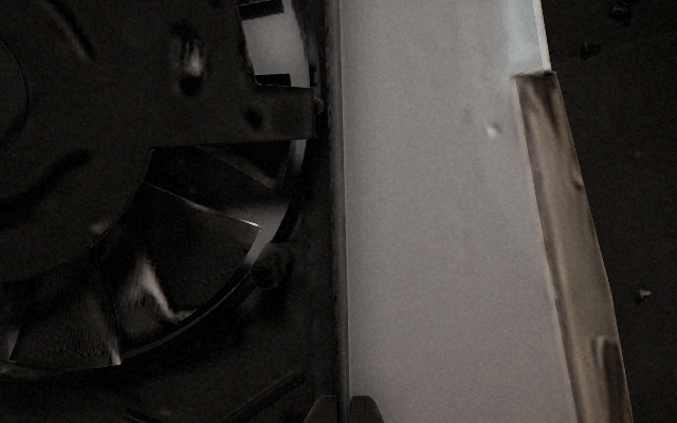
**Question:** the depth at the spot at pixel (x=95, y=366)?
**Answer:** About 10.2cm.

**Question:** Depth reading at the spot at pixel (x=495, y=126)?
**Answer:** About 10.0cm.

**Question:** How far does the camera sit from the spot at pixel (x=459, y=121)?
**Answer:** About 10.0cm.

